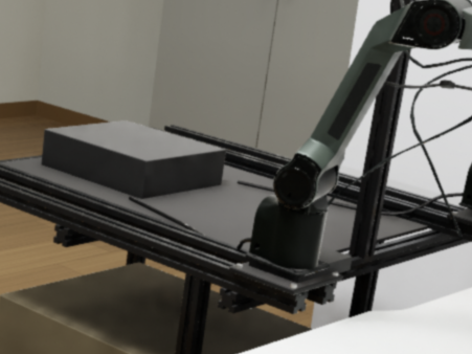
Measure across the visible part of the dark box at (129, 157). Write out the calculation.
True size ≈ 34.5 cm
Edges: (44, 133), (220, 184)
Size in pixels = √((220 - 44)² + (184 - 133)²) = 183 px
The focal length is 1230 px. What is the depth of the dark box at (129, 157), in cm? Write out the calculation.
Depth = focal length · true size / size in pixels = 1230 · 34.5 / 183 = 231.9 cm
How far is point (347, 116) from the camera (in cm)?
162.7
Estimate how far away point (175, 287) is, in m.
2.497
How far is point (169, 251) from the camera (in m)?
1.827
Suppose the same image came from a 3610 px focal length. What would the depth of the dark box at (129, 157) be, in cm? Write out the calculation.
Depth = focal length · true size / size in pixels = 3610 · 34.5 / 183 = 680.6 cm
